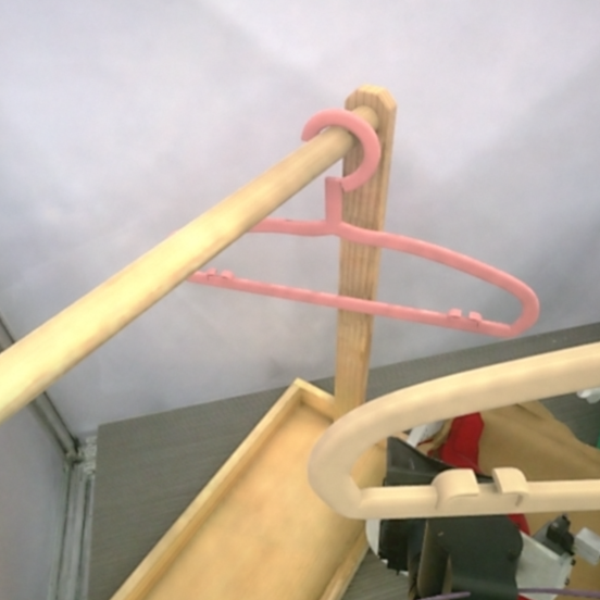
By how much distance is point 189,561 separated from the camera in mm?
716

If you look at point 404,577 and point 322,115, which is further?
point 404,577

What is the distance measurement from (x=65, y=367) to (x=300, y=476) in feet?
2.01

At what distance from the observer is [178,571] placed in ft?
2.32

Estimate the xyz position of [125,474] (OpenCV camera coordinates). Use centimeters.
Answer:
(-28.6, 28.6, 81.9)

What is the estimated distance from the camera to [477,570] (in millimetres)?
279

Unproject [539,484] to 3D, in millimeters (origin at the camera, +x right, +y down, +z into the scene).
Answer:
(92, 71, 191)

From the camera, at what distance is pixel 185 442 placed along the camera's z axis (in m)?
0.86

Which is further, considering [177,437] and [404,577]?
[177,437]

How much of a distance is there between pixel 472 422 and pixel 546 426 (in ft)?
0.34

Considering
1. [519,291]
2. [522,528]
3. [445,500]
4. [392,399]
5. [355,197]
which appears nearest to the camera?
[392,399]

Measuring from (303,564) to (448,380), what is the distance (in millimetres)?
668

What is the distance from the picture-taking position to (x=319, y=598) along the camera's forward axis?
0.68 meters

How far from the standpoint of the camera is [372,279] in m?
0.58

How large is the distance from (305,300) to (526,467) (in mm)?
436

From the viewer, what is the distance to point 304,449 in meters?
0.84

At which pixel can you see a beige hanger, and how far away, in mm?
(571, 495), 190 mm

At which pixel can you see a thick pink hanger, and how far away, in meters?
[289,226], 0.512 meters

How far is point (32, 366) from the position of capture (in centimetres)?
24.7
